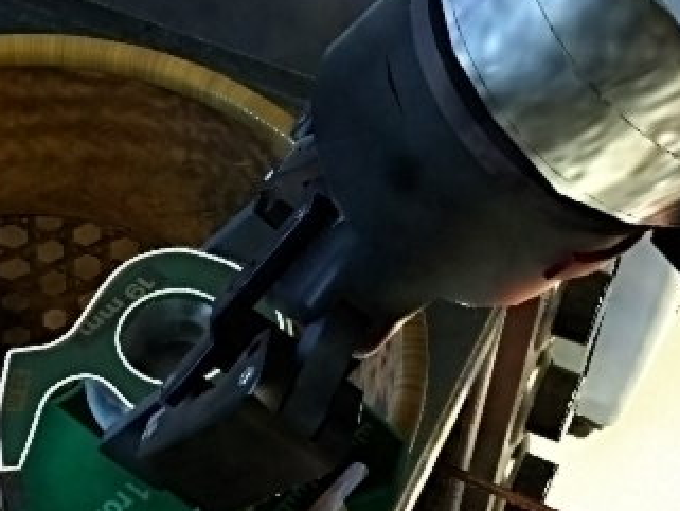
farthest of the oven wire rack at (517, 497) and the spot at pixel (602, 350): The spot at pixel (602, 350).
the spot at pixel (609, 310) vs the spot at pixel (297, 98) farther: The spot at pixel (609, 310).
closer one (the spot at pixel (142, 310), the spot at pixel (276, 79)): The spot at pixel (142, 310).
sensor-to-spot at pixel (117, 128) distance: 677 millimeters.
